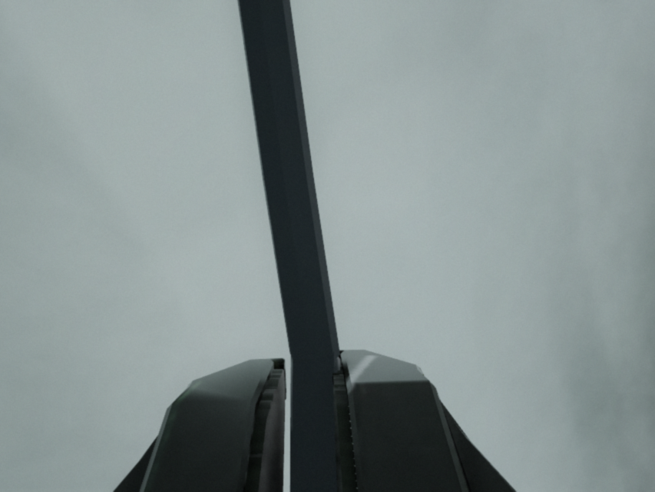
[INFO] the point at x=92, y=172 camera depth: 0.107m
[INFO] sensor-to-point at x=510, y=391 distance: 0.200m
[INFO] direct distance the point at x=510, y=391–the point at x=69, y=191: 0.145m
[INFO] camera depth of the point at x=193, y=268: 0.123m
